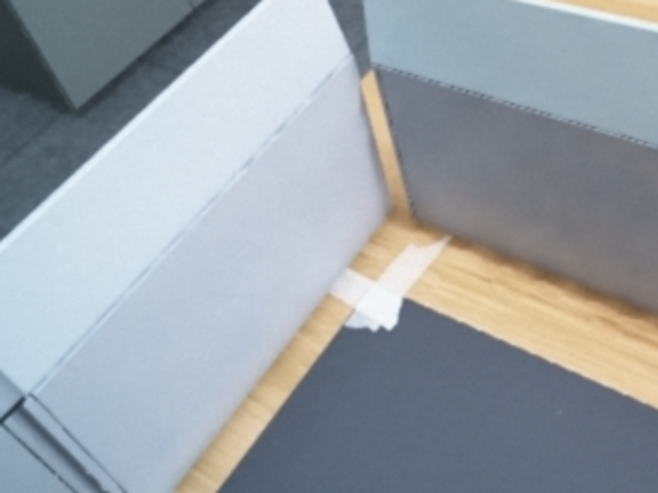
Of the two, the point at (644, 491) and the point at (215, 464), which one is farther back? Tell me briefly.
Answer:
It would be the point at (215, 464).
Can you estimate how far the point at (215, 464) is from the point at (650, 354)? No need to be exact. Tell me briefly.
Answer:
I'd say 0.35 m.
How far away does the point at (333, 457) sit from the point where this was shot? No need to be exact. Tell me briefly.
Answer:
The camera is 0.68 m from the point at (333, 457).
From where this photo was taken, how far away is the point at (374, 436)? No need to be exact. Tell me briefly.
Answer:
Close to 0.68 m.
